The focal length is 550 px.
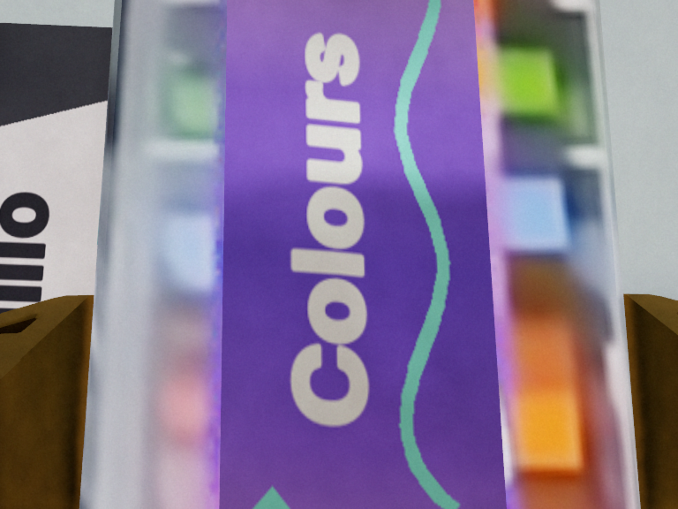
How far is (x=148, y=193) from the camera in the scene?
8.0 centimetres

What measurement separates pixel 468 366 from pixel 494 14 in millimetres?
53

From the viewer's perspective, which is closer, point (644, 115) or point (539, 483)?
point (539, 483)

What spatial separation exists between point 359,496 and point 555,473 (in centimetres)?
2.6

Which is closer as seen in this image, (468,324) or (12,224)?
(468,324)

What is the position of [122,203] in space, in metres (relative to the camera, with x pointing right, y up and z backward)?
(-0.031, 0.007, -0.079)

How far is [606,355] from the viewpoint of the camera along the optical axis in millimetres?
77

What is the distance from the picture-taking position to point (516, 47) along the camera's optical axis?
0.084 meters

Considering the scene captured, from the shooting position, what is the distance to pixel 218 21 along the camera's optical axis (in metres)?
0.084

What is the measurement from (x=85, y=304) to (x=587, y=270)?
7.2cm

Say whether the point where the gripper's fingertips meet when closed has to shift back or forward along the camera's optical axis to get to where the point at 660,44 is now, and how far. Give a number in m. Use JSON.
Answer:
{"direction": "forward", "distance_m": 0.048}

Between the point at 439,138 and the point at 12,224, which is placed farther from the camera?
the point at 12,224

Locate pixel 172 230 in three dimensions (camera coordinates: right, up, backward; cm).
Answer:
(-2.4, 0.3, -7.9)

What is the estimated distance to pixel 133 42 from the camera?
0.273 ft

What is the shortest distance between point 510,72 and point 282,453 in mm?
64

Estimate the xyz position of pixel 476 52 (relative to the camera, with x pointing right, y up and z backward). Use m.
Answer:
(0.021, 0.030, -0.083)

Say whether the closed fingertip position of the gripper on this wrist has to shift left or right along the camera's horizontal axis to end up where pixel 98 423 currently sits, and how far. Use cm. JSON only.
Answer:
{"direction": "left", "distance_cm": 3.5}

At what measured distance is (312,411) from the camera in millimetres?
75

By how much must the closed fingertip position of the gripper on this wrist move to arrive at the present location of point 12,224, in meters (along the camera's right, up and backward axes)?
(-0.088, 0.017, -0.058)

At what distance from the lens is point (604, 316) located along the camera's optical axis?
7.7cm

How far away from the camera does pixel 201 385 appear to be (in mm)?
76

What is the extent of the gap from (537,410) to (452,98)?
1.80 inches

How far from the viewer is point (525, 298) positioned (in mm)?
78

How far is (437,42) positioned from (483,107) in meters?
0.012

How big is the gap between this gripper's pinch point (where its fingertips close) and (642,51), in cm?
10.8
